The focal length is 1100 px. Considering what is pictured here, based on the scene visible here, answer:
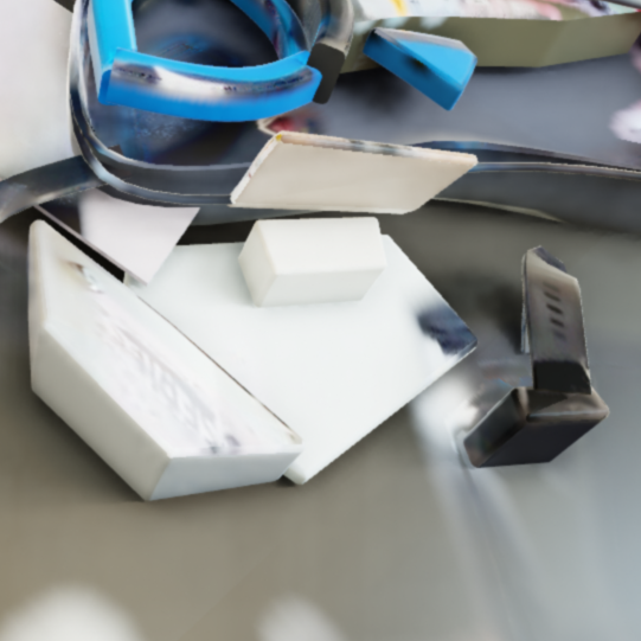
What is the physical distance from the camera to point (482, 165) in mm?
408

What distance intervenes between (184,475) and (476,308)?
14.8 centimetres

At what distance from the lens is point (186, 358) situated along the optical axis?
13.80 inches

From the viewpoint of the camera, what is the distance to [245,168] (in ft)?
1.238

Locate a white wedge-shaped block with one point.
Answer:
[121, 359]

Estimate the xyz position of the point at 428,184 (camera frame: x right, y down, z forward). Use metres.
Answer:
(0.036, -0.045, 0.362)

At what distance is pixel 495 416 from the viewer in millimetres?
385

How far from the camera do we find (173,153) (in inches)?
15.39

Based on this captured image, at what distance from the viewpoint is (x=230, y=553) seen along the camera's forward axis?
370 mm

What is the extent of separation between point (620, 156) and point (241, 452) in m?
0.216

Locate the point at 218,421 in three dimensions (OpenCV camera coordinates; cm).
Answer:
(-3.1, 3.1, 33.9)

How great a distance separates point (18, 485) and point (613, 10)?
0.963 feet

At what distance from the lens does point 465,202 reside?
453 mm

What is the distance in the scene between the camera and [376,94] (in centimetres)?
43.0

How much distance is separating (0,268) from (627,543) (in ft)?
0.820
